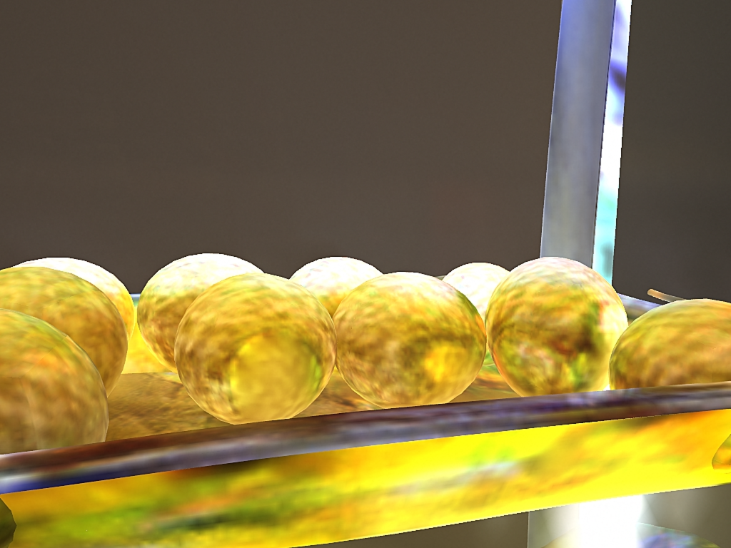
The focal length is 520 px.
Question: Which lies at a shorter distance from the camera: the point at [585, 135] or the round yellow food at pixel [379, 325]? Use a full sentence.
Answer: Between the point at [585, 135] and the round yellow food at pixel [379, 325], the one that comes first in depth is the round yellow food at pixel [379, 325].

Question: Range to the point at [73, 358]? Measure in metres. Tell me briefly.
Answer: The point at [73, 358] is at a depth of 0.111 metres.

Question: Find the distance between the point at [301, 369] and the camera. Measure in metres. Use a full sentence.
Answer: The camera sees the point at [301, 369] at a depth of 0.158 metres.

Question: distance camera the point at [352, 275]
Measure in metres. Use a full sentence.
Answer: The distance from the camera to the point at [352, 275] is 0.222 metres.

